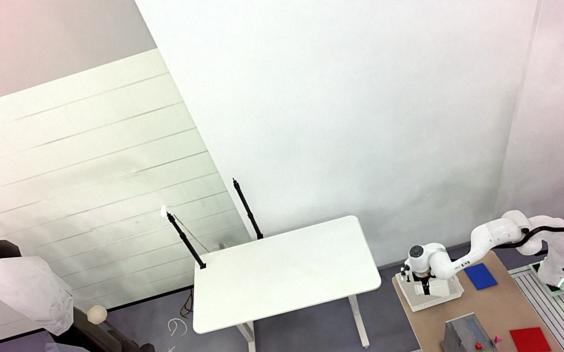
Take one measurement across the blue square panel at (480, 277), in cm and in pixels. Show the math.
Physical size ≈ 13.7 cm
Edge pixels: (473, 265), (487, 287)
Size in pixels = √((487 - 473)² + (287 - 265)²) = 26 px
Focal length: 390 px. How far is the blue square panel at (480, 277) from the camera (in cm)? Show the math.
Depth = focal length · physical size / size in pixels = 390 · 13.7 / 26 = 205.5 cm
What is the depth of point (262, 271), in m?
2.484
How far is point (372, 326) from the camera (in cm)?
297.8
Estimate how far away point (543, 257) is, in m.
3.041
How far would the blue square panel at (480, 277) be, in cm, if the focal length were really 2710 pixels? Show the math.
Depth = focal length · physical size / size in pixels = 2710 · 13.7 / 26 = 1428.0 cm
